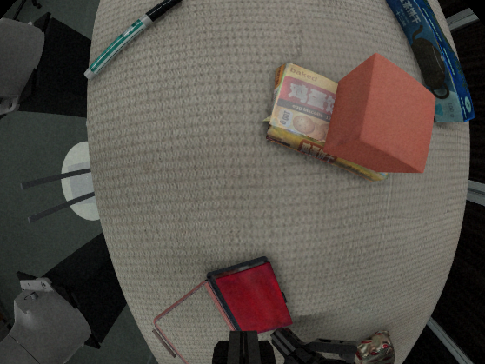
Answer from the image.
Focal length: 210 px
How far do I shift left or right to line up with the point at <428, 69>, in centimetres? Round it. right 26 centimetres
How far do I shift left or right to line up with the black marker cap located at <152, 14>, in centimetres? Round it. left 10 centimetres
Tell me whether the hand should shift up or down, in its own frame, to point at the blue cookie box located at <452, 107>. up
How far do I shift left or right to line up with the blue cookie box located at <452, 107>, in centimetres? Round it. right 28 centimetres
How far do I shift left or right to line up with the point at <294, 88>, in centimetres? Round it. right 5 centimetres
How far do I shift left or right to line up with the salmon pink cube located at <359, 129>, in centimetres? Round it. right 8 centimetres
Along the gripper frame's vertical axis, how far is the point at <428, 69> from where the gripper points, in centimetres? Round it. up 24 centimetres
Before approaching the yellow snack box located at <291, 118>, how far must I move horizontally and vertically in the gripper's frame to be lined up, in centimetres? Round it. right 5 centimetres and up 13 centimetres
